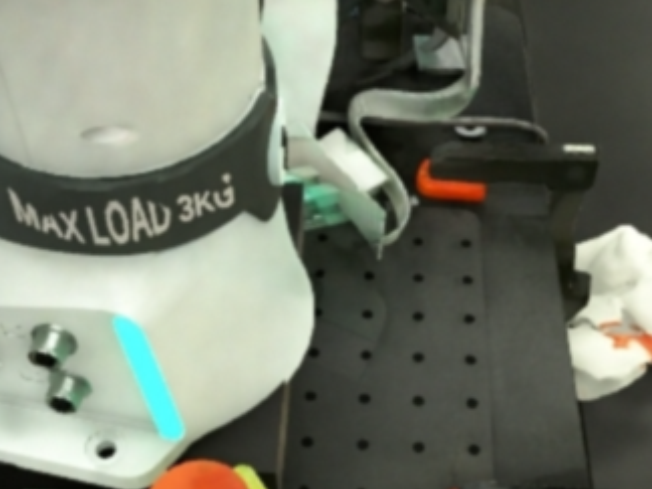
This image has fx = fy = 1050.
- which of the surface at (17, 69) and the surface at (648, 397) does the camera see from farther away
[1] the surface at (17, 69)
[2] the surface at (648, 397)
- 2
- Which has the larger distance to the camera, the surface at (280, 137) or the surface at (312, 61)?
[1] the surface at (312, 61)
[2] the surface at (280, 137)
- 1
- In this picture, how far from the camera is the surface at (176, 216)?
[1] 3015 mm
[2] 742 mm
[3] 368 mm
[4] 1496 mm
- 3
